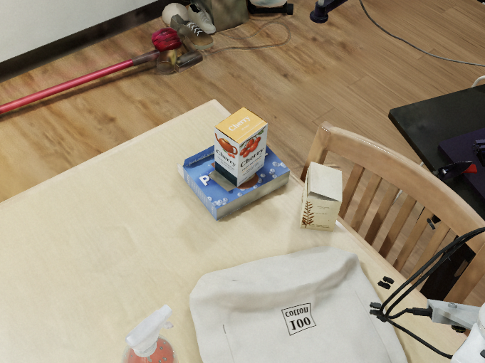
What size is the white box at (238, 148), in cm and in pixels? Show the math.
Actual span ≈ 17.5 cm
Edges: (233, 188), (244, 106)
Span in the image = √((244 − 233)² + (188 − 106)²) = 83 px
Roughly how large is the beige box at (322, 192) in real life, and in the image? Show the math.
Actual span ≈ 13.9 cm
Edges: (314, 229), (328, 167)
Span in the image = √((328 − 314)² + (229 − 167)²) = 64 px
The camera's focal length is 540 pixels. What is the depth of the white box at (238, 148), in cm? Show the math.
Depth = focal length × actual span ÷ span in the image = 540 × 17.5 ÷ 83 = 113.9 cm
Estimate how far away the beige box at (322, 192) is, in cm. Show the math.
Depth = focal length × actual span ÷ span in the image = 540 × 13.9 ÷ 64 = 117.3 cm
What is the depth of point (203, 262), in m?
1.075
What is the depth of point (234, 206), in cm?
114.7
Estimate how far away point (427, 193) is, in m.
1.135
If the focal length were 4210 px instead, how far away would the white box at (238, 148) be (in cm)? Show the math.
Depth = focal length × actual span ÷ span in the image = 4210 × 17.5 ÷ 83 = 887.7 cm
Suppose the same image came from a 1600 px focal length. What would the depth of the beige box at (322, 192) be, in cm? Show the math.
Depth = focal length × actual span ÷ span in the image = 1600 × 13.9 ÷ 64 = 347.5 cm
